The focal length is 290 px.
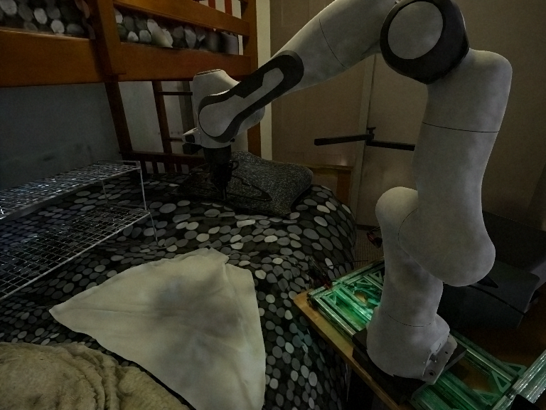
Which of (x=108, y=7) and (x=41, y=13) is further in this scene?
(x=108, y=7)

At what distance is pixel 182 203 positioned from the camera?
5.074 ft

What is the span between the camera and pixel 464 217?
0.458 metres

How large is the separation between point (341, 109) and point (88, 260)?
2.027 metres

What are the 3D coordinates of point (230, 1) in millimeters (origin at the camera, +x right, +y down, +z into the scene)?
(-220, -1056, 1527)

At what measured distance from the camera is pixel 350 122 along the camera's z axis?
2382 mm

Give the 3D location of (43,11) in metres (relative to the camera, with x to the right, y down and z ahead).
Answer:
(-0.490, -0.412, 0.626)

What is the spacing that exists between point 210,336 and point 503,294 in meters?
0.746

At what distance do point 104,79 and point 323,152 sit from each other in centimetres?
200.6

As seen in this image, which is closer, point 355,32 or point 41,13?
point 355,32

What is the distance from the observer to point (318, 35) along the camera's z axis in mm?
502

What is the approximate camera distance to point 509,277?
2.357ft

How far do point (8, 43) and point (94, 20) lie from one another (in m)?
0.209

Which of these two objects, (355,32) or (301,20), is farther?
(301,20)

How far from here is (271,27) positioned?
2.275 metres

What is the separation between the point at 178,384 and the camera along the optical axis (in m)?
0.662

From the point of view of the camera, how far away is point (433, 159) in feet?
1.541
